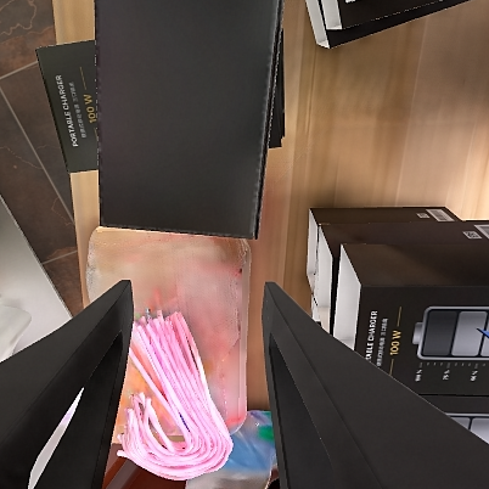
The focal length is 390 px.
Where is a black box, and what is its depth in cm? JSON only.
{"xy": [161, 15], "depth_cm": 12.4}
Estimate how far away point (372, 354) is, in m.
0.303
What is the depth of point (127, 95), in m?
0.132
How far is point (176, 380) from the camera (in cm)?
51.8
